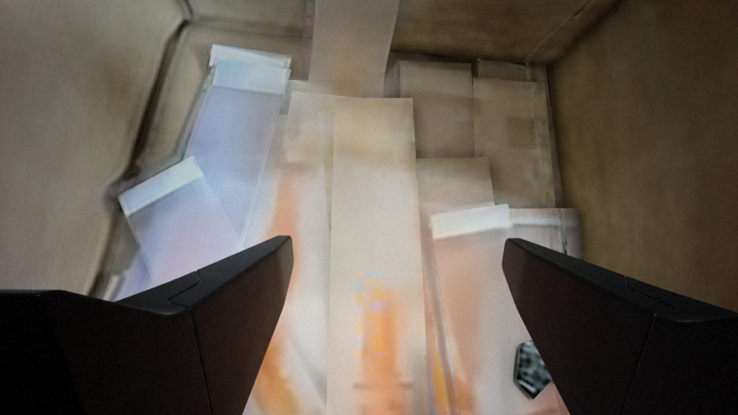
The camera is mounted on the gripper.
Compute the x-y correction (gripper frame, no approach) needed to point the gripper at the plastic sleeve at [233, 135]. (in cm) Round it. -> 9 cm left, then 2 cm up
Compute the x-y correction (gripper frame, no approach) needed to point the gripper at the spot at [406, 36]. (in cm) Round it. -> 1 cm right, then 8 cm up
For the spot at [571, 180], what's the left/right correction for the gripper, in cm? Round it. -> 10 cm right
How far in front of the end effector tip, along its axis, is the plastic strip at [386, 222], in cm? Round it. -> Approx. 7 cm
